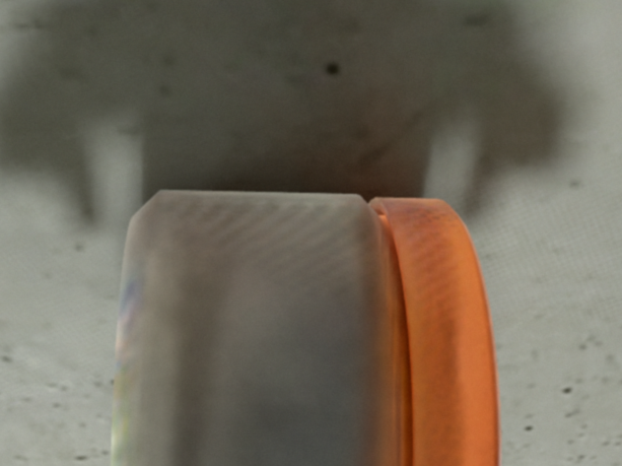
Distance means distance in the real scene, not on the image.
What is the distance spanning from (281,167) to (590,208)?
7.0 cm

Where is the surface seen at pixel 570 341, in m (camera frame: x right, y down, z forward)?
(0.064, 0.027, 0.264)

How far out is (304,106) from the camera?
21.6cm

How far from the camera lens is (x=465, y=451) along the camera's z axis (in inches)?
6.50

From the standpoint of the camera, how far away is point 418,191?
232 mm

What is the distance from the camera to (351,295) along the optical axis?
0.172 metres

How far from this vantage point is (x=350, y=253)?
0.178m

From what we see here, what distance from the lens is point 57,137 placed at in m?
0.217

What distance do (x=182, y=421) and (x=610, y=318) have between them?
136 mm

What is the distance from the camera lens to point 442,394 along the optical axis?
166mm

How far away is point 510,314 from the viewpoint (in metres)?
0.257

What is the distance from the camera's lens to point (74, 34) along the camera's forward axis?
203mm

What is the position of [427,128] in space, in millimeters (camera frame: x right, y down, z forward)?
(24, -22, 222)

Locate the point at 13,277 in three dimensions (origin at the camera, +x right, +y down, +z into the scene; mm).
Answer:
(-68, 10, 240)
